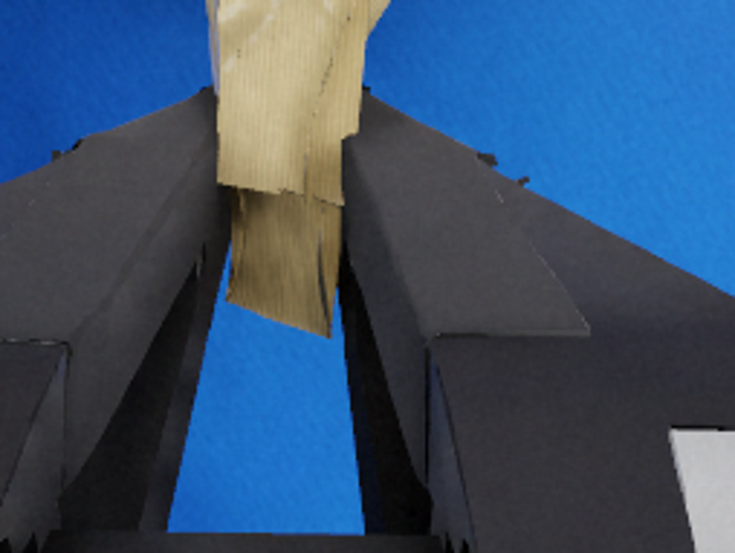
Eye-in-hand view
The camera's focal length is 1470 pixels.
Does point 114,476 fall at a range of less than 70 millimetres from the camera?
no
Quick one: depth of point 380,76?
215 millimetres
From the viewpoint of this shot, is point 65,169 under 200 millimetres away?
yes
What's the range from the camera to point 131,409?
130 millimetres
depth from camera for point 340,424
223 millimetres
